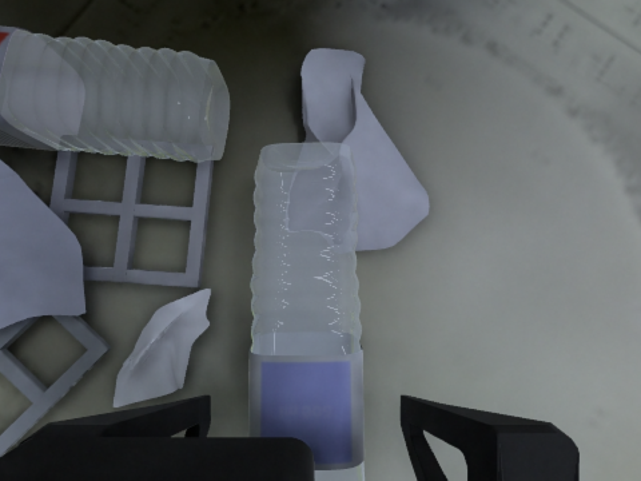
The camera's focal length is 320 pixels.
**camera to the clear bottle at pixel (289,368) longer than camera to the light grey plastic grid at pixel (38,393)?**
no

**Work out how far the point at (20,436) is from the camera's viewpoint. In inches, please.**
Roughly 6.7 inches.

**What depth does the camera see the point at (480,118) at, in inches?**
Roughly 8.0 inches.

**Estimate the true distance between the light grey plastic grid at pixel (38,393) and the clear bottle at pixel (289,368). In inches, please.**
About 5.9 inches, straight-line.

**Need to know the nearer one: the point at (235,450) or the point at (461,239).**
The point at (235,450), by the look of it.

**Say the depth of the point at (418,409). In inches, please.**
Close to 5.0 inches.

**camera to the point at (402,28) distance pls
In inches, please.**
Roughly 8.2 inches.

